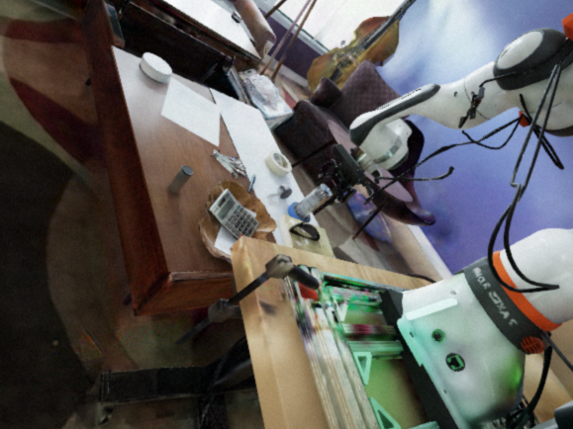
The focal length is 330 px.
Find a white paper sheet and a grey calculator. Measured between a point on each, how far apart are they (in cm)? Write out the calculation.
White paper sheet: at (188, 117), depth ≈ 114.0 cm
Grey calculator: at (230, 219), depth ≈ 88.8 cm
Gap across the image ≈ 39.9 cm
Depth gap = 114.0 − 88.8 = 25.2 cm
Straight-line distance = √(gap across the image² + depth gap²) = √(39.9² + 25.2²) = 47.2 cm
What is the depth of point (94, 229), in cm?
111.1
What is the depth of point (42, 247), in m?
0.968
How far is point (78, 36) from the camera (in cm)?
171.2
